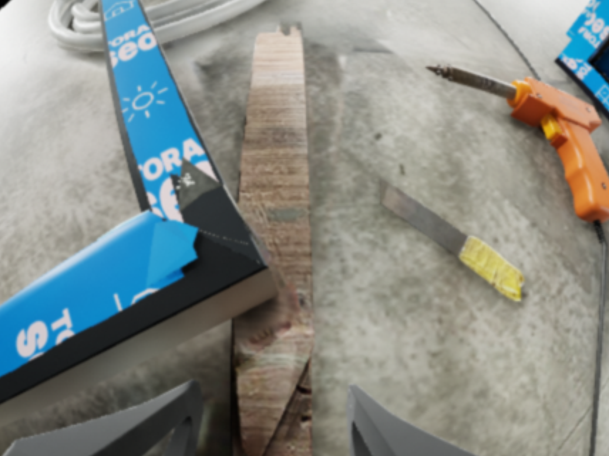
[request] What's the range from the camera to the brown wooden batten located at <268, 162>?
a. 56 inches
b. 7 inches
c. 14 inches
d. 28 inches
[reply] b.
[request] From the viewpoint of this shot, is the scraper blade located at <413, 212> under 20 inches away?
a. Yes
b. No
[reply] a.
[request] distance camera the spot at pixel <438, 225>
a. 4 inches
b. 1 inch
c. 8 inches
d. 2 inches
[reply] c.
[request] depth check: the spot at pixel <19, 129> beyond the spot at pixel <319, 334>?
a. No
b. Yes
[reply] b.
